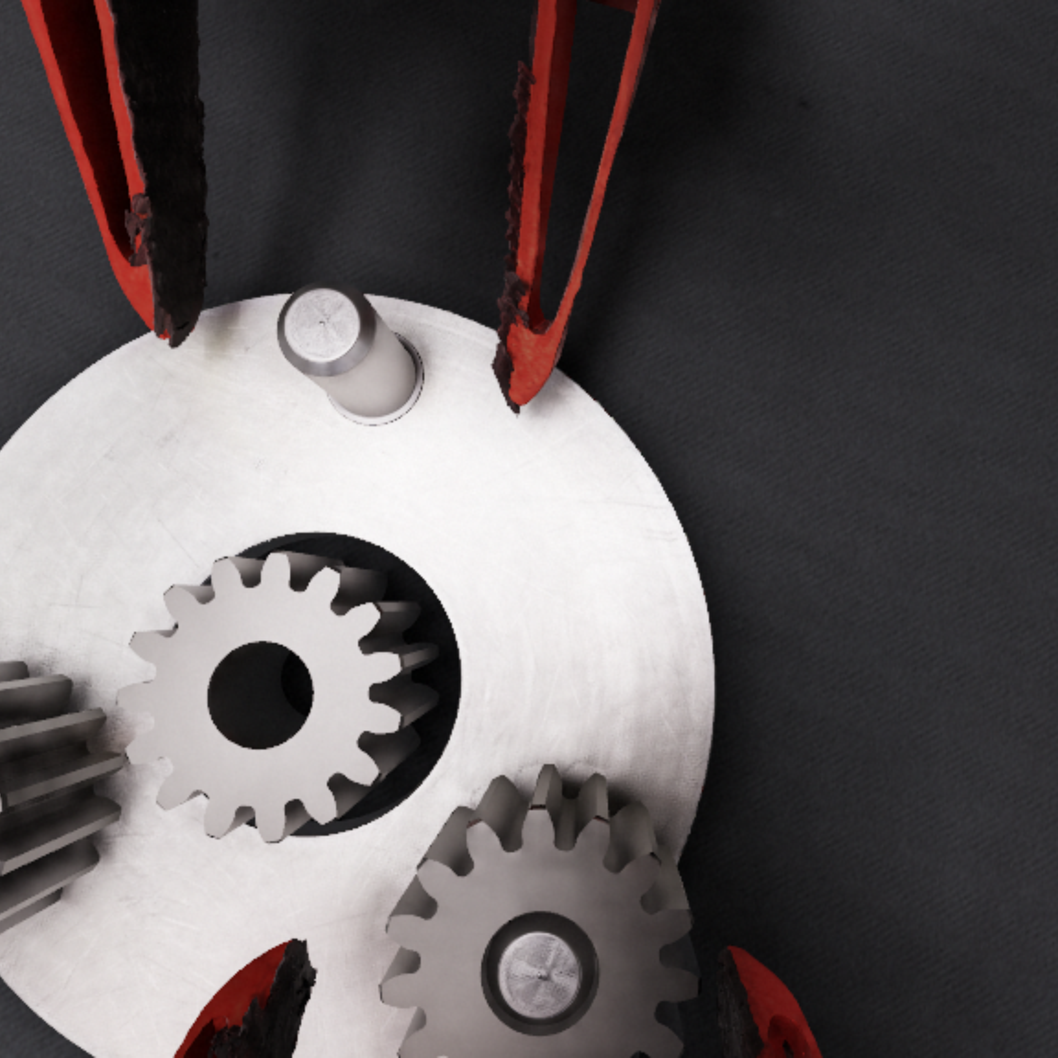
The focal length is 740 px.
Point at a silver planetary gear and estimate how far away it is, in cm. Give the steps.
Location: (436, 922)
Edges: (391, 911), (690, 911)
Size in the image = 690 − 391 = 299 px
Actual size ≈ 4.0 cm
Distance from the camera = focal length × actual size / size in the image = 740 × 4.0 / 299 = 9.9 cm
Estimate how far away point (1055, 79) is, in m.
0.145
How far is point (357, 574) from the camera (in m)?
0.118
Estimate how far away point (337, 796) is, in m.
0.108
